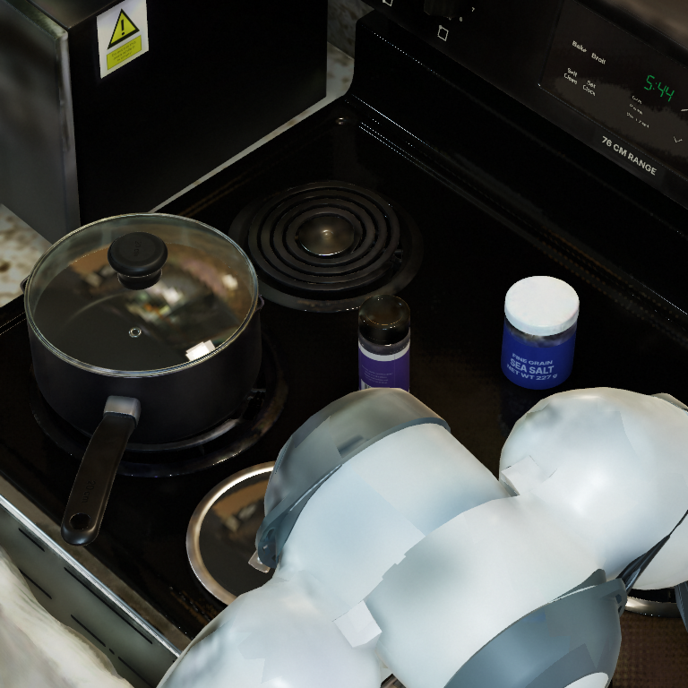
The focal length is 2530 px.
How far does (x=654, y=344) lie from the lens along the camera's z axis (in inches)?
91.02

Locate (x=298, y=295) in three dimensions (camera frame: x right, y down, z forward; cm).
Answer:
(-4.3, -4.7, 241.5)

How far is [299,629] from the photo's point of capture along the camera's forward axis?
128.7 cm

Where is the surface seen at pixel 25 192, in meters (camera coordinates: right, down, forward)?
(-0.311, -0.148, 2.467)

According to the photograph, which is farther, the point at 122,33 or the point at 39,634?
the point at 122,33

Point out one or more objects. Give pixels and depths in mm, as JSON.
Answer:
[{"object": "black pot", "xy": [84, 392], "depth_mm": 2170}, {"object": "stove burner coil", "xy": [323, 244], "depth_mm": 2393}, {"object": "small blue jar", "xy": [552, 369], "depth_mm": 2255}, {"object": "glass lid", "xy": [94, 296], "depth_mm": 2182}]

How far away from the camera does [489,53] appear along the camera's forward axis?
2.321 meters

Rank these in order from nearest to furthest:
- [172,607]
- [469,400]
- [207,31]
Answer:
1. [172,607]
2. [469,400]
3. [207,31]

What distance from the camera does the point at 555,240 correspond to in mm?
2397

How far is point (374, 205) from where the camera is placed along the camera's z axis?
2458mm

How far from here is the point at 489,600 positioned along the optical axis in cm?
127.8

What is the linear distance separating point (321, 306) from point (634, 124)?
34.1 cm

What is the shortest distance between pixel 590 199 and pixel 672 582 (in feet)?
3.130

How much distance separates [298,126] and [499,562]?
50.54 inches

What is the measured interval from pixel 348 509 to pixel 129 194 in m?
1.211

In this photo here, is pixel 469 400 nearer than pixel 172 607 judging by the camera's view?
No

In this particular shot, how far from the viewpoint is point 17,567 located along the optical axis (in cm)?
223.4

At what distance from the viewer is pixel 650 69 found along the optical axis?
7.212ft
